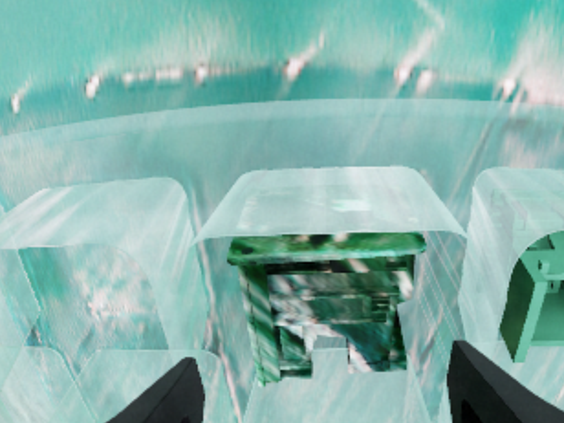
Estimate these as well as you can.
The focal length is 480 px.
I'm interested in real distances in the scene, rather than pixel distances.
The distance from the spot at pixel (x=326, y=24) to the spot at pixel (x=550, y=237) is 10.9 cm.
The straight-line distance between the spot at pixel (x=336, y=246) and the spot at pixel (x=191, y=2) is 9.9 cm.
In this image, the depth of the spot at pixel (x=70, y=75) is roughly 17.1 cm.
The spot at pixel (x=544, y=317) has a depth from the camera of 15.4 cm.
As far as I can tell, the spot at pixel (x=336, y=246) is 13.9 cm from the camera.
